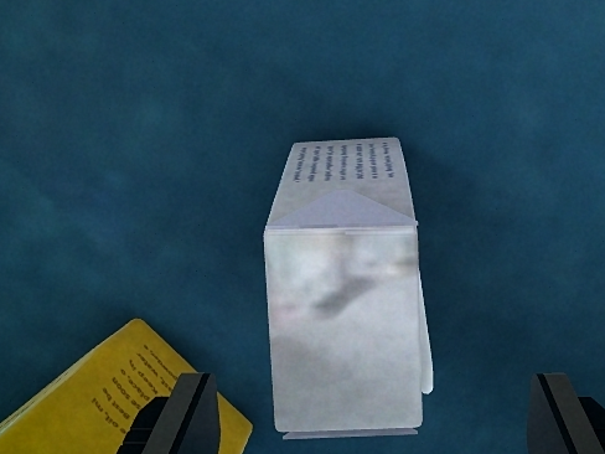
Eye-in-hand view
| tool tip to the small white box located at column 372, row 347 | 27 millimeters |
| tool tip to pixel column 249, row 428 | 155 millimeters |
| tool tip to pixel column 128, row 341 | 141 millimeters |
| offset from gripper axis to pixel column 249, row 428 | 55 millimeters to the left, then 96 millimeters down |
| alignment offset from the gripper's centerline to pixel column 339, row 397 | 10 millimeters to the left, then 18 millimeters down |
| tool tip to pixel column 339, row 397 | 33 millimeters |
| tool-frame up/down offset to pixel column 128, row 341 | 43 millimeters down |
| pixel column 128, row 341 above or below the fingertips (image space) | above |
